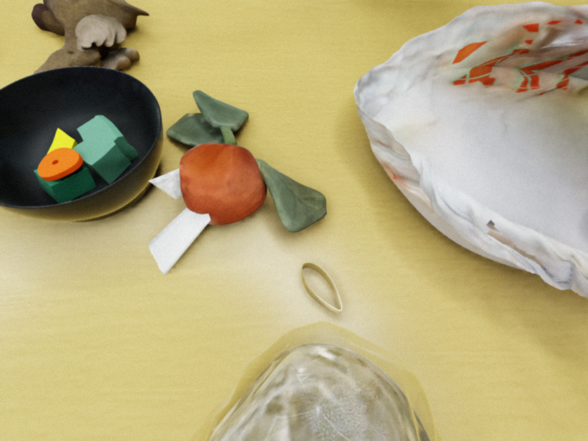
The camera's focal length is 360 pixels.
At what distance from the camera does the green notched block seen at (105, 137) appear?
13.8 in
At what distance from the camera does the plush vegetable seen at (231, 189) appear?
12.1 in
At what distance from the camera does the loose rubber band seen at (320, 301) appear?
12.3 in
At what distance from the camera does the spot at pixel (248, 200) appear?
12.7 in
